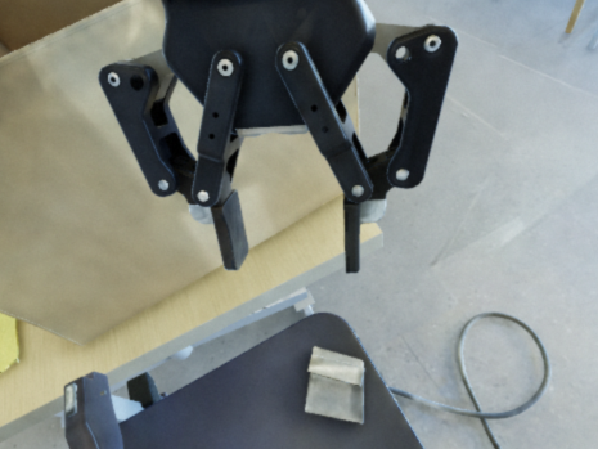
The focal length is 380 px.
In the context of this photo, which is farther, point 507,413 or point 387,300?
point 387,300

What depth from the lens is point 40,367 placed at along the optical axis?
38.8 cm

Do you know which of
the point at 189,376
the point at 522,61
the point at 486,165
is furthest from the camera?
the point at 522,61

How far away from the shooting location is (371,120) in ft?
5.019

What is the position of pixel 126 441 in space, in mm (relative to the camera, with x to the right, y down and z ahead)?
(-123, 156, 271)

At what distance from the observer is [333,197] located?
0.429 meters

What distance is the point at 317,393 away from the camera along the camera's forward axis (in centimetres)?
26.0

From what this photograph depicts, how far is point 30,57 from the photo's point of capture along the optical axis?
20.4 cm

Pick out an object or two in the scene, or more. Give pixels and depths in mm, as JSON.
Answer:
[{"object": "metal bracket", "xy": [331, 384], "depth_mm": 261}]

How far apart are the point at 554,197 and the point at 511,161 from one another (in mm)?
182

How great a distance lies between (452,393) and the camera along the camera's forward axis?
0.948 m

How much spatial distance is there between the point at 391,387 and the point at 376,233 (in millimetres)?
707

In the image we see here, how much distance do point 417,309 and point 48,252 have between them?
0.970m

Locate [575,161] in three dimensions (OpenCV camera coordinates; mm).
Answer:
(885, -202, 1243)

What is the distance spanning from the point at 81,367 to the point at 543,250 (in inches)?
45.97

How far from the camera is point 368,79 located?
65.78 inches

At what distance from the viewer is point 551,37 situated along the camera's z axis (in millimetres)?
1583

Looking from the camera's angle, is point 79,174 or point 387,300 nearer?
point 79,174
